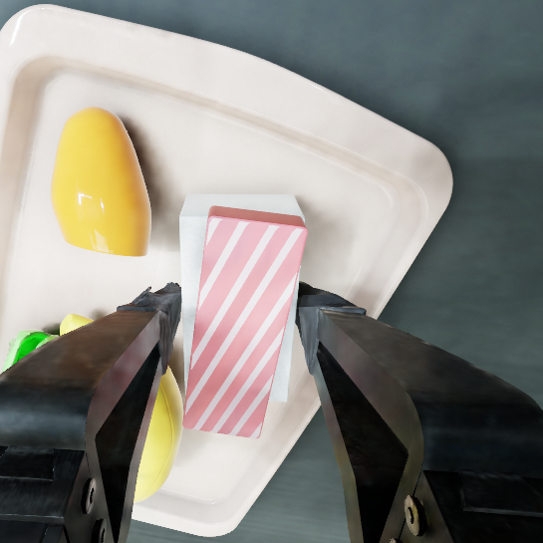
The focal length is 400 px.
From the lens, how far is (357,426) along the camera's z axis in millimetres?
109

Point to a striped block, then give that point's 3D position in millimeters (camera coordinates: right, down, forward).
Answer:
(242, 281), at (-11, 2, 109)

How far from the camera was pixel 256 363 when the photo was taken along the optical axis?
0.403ft

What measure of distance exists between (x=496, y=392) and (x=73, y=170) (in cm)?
10.9

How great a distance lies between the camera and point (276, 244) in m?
0.105

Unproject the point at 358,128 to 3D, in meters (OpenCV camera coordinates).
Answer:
(0.022, -0.044, 0.124)

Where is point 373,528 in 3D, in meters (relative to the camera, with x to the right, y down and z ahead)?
(0.018, 0.054, 0.097)

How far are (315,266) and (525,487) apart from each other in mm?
96

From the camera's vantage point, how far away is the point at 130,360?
0.086 metres

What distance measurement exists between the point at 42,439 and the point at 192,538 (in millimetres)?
220

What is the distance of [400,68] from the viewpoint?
128 mm

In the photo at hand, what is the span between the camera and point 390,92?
132 mm

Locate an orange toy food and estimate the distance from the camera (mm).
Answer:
(89, 161), 104 mm

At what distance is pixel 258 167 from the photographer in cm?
13.6

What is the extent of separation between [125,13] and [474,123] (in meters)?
0.116

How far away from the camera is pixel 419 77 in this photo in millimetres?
131
